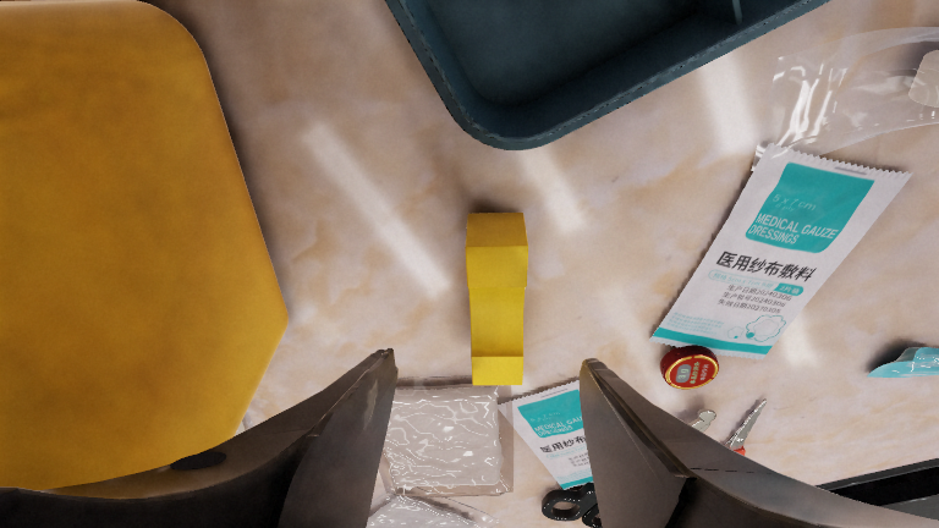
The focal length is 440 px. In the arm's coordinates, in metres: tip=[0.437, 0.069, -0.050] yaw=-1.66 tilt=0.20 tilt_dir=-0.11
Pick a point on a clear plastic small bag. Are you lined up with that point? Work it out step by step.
Clear plastic small bag: at (869, 69)
Going straight down, the gripper lands at: (485, 281)
Offset right in the picture ≈ 0.117 m
Offset up in the picture ≈ 0.072 m
Picture right, in the arm's axes = (cos(yaw), sin(yaw)) = (cos(-1.66), sin(-1.66)) = (-0.089, -0.996)
Picture up, in the arm's axes = (-sin(yaw), cos(yaw)) = (0.996, -0.089)
Move = offset right × picture right + offset up × picture up = 0.117 × (-0.089, -0.996) + 0.072 × (0.996, -0.089) = (0.061, -0.123) m
Target = tip + move = (0.437, 0.069) + (0.061, -0.123) = (0.498, -0.054) m
Distance to move = √(0.061² + (-0.123)²) = 0.137 m
Lined up (within 0.02 m)? 0.137 ≥ 0.02, so no
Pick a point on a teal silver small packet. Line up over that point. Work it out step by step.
Teal silver small packet: at (912, 359)
Going straight down, the gripper lands at: (485, 281)
Offset right in the picture ≈ 0.199 m
Offset up in the picture ≈ -0.056 m
Picture right, in the arm's axes = (cos(yaw), sin(yaw)) = (cos(-1.66), sin(-1.66)) = (-0.089, -0.996)
Picture up, in the arm's axes = (-sin(yaw), cos(yaw)) = (0.996, -0.089)
Move = offset right × picture right + offset up × picture up = 0.199 × (-0.089, -0.996) + (-0.056) × (0.996, -0.089) = (-0.073, -0.193) m
Target = tip + move = (0.437, 0.069) + (-0.073, -0.193) = (0.364, -0.124) m
Distance to move = √((-0.073)² + (-0.193)²) = 0.206 m
Lined up already (within 0.02 m)? 0.206 ≥ 0.02, so no
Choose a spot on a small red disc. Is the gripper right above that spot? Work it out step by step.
Small red disc: at (675, 372)
Going straight down, the gripper lands at: (485, 281)
Offset right in the picture ≈ 0.096 m
Offset up in the picture ≈ -0.070 m
Picture right, in the arm's axes = (cos(yaw), sin(yaw)) = (cos(-1.66), sin(-1.66)) = (-0.089, -0.996)
Picture up, in the arm's axes = (-sin(yaw), cos(yaw)) = (0.996, -0.089)
Move = offset right × picture right + offset up × picture up = 0.096 × (-0.089, -0.996) + (-0.070) × (0.996, -0.089) = (-0.078, -0.089) m
Target = tip + move = (0.437, 0.069) + (-0.078, -0.089) = (0.359, -0.020) m
Distance to move = √((-0.078)² + (-0.089)²) = 0.118 m
Lined up (within 0.02 m)? 0.118 ≥ 0.02, so no
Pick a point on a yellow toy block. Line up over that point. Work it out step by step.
Yellow toy block: at (494, 317)
Going straight down, the gripper lands at: (485, 281)
Offset right in the picture ≈ 0.004 m
Offset up in the picture ≈ -0.026 m
Picture right, in the arm's axes = (cos(yaw), sin(yaw)) = (cos(-1.66), sin(-1.66)) = (-0.089, -0.996)
Picture up, in the arm's axes = (-sin(yaw), cos(yaw)) = (0.996, -0.089)
Move = offset right × picture right + offset up × picture up = 0.004 × (-0.089, -0.996) + (-0.026) × (0.996, -0.089) = (-0.026, -0.002) m
Target = tip + move = (0.437, 0.069) + (-0.026, -0.002) = (0.411, 0.067) m
Distance to move = √((-0.026)² + (-0.002)²) = 0.026 m
Lined up already (within 0.02 m)? 0.026 ≥ 0.02, so no
